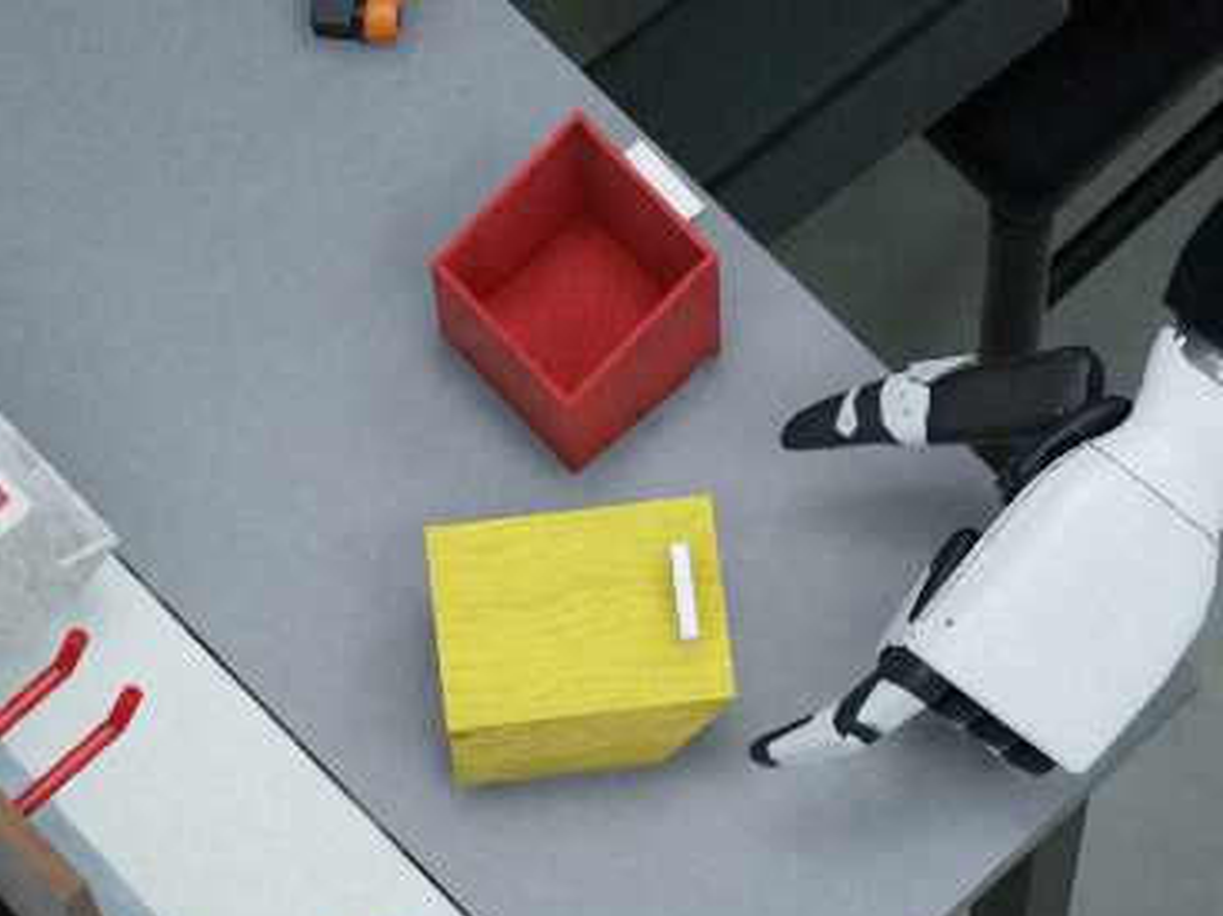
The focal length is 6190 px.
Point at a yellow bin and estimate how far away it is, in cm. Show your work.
Position in the image: (541, 657)
Edge pixels: (440, 657), (725, 624)
Apparent span = √((725 - 440)² + (657 - 624)²) = 287 px
True span ≈ 9.7 cm
Depth = focal length · true span / apparent span = 6190 · 9.7 / 287 = 209.2 cm
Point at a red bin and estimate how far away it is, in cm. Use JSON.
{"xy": [624, 324], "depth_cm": 218.8}
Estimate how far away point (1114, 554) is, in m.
2.03
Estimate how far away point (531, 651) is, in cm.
208.7
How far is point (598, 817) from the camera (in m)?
2.14
